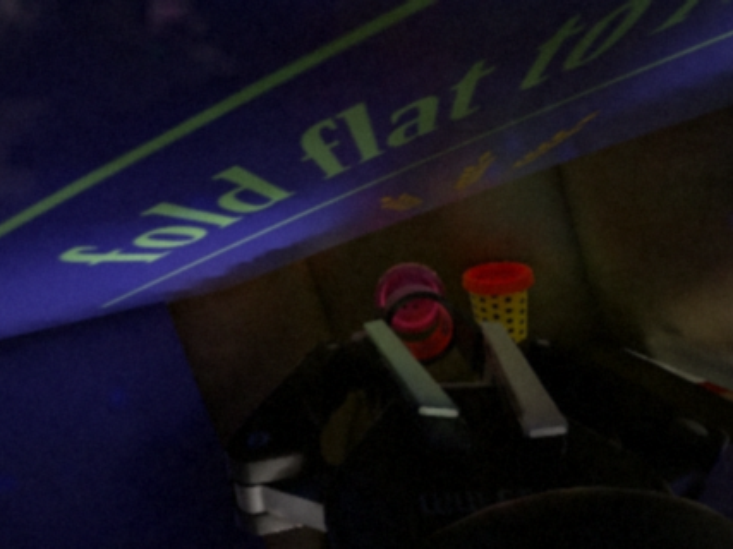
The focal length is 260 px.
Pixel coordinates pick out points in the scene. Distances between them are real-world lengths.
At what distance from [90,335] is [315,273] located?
0.180 metres

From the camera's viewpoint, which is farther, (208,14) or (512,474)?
(512,474)

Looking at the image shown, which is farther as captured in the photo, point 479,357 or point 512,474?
point 479,357

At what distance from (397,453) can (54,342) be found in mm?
86

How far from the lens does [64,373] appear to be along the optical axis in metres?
0.067

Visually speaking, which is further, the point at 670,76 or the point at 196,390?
the point at 196,390

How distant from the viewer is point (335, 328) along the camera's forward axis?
0.837 ft

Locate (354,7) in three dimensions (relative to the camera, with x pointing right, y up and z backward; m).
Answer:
(-0.001, 0.019, -0.019)

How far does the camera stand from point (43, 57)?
0.052ft

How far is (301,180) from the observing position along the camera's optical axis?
4.2 centimetres

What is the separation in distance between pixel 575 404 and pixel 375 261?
172 mm

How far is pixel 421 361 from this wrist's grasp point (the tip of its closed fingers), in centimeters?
2.6

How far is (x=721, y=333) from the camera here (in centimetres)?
12.9

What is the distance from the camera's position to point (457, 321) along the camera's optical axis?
15.1 centimetres

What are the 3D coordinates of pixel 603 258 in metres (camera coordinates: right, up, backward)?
(0.187, 0.012, -0.190)

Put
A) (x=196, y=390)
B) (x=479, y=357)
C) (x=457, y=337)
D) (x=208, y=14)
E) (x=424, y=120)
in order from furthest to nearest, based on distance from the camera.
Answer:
(x=457, y=337)
(x=479, y=357)
(x=196, y=390)
(x=424, y=120)
(x=208, y=14)

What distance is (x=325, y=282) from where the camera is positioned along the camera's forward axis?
9.83 inches

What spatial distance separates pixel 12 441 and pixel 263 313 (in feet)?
0.347

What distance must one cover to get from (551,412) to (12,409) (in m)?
0.123

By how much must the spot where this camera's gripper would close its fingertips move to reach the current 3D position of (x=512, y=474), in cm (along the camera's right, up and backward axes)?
(0.1, -1.9, 10.7)

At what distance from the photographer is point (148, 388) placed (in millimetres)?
82

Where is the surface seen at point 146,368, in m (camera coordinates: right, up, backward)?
(-0.064, -0.028, -0.083)

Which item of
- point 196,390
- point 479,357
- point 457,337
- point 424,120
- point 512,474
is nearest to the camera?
point 424,120

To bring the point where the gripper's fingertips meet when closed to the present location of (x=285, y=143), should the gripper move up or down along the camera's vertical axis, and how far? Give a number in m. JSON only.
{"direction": "up", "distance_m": 0.045}

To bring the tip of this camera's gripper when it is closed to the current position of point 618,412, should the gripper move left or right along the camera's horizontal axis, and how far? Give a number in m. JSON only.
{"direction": "right", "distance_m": 0.047}

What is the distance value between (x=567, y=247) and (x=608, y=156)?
78mm

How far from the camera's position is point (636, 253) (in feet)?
0.530
